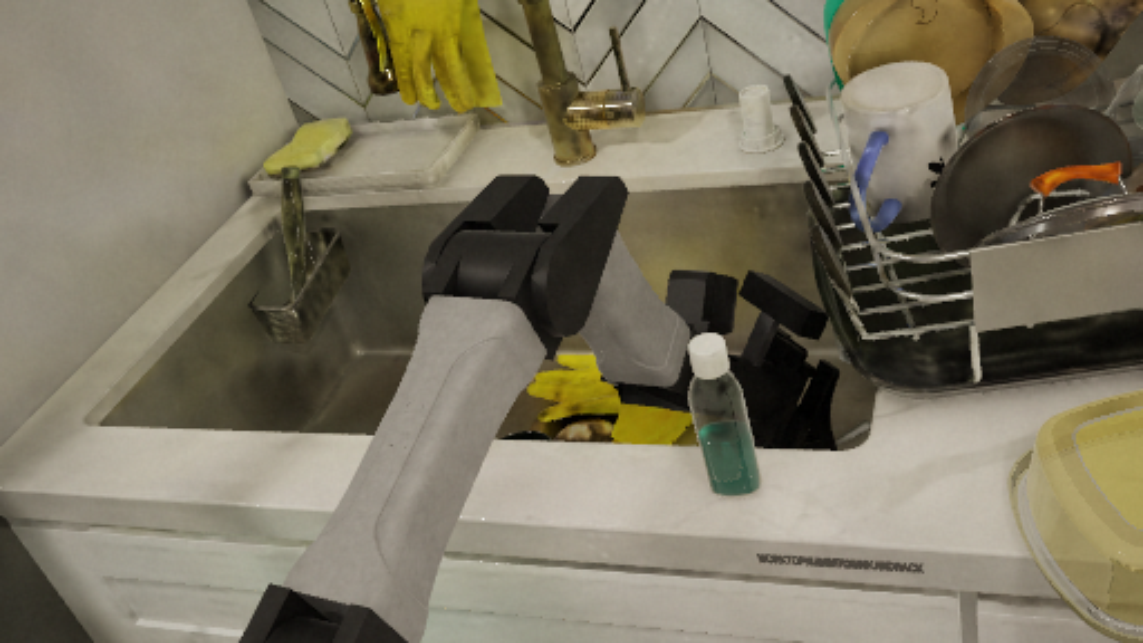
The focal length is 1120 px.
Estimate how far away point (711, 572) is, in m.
0.778
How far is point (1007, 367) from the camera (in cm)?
78.2
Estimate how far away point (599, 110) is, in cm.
116.9
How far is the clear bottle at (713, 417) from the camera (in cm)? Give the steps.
Real size ≈ 3.3 cm
Edges: (694, 422), (745, 410)
Size in the image = √((745 - 694)² + (422 - 410)²) = 52 px
Depth = focal length · real size / size in the image = 1120 · 3.3 / 52 = 71.1 cm
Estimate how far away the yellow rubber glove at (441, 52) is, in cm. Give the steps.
Real size ≈ 10.5 cm
Edges: (393, 64), (486, 41)
Size in the image = √((486 - 393)² + (64 - 41)²) = 96 px
Depth = focal length · real size / size in the image = 1120 · 10.5 / 96 = 122.5 cm
